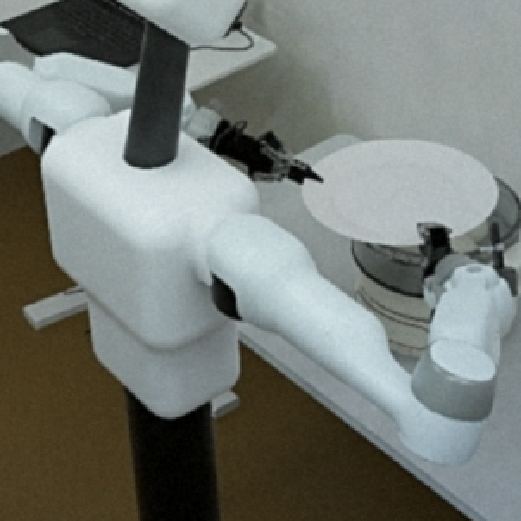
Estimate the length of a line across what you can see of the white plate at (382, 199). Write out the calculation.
True size ≈ 31.7 cm
Edge pixels: (302, 192), (498, 192)
Size in pixels = 498 − 302 = 196 px
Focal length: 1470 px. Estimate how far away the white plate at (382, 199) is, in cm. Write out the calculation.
Depth = focal length × true size ÷ size in pixels = 1470 × 31.7 ÷ 196 = 237.8 cm
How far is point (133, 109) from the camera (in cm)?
196.1
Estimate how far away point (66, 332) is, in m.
3.838
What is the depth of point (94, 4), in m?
3.331
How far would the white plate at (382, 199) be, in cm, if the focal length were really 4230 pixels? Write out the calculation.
Depth = focal length × true size ÷ size in pixels = 4230 × 31.7 ÷ 196 = 684.1 cm
